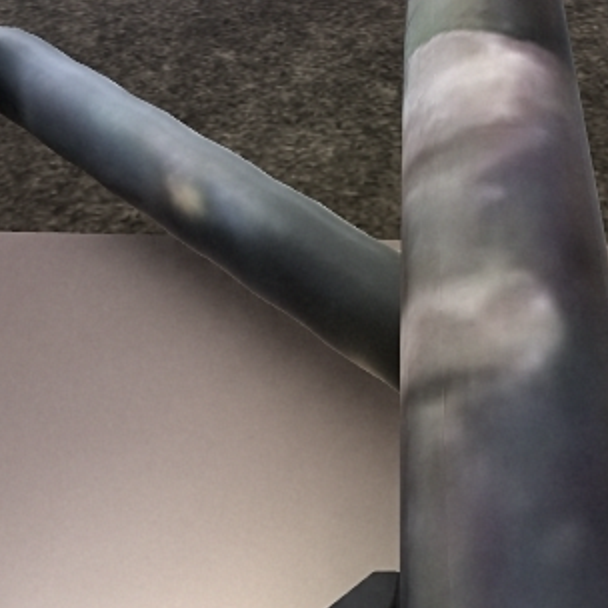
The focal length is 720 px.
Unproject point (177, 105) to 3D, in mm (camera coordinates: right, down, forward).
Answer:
(-147, -241, 943)

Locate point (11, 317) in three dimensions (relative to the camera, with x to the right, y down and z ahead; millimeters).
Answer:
(-106, 6, 289)

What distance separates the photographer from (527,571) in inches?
3.00

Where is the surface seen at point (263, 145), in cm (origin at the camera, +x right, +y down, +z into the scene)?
(-4.1, -18.3, 87.6)

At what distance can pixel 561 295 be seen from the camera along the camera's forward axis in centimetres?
9.9

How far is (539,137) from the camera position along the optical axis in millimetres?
119

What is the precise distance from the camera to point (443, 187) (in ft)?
0.39

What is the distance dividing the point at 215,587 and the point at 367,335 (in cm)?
8.7

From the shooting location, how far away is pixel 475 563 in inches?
3.13

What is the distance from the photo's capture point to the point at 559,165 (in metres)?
0.12

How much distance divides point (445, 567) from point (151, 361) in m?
0.20

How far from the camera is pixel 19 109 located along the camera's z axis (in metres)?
0.33

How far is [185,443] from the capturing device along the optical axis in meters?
0.24

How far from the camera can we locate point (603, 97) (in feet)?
2.80

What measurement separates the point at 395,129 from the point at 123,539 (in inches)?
28.20

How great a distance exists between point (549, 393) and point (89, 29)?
1099 millimetres

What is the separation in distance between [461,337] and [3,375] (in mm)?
215
